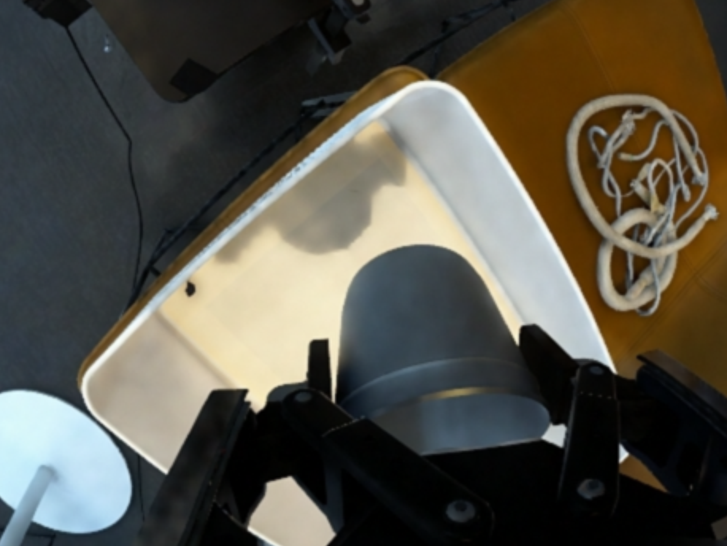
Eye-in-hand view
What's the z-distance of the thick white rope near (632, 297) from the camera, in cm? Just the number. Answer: 48.3
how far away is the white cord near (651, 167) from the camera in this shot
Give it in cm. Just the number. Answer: 46.0
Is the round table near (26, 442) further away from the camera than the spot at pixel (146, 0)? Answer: yes
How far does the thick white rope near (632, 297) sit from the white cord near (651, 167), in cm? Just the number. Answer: 15.8
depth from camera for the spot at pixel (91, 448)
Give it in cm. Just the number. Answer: 110.8
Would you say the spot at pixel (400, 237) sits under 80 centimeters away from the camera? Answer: yes
